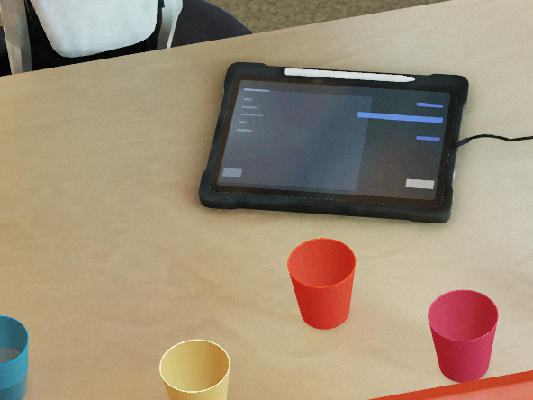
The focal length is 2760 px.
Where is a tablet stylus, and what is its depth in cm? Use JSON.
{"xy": [288, 72], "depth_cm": 351.7}
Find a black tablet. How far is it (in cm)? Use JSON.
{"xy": [378, 160], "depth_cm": 339.5}
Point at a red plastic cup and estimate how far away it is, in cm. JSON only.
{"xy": [320, 262], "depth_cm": 323.3}
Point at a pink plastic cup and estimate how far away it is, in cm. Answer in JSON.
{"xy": [454, 326], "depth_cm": 316.6}
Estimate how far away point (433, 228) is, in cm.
332.6
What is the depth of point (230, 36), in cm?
421.3
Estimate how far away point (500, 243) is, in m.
3.299
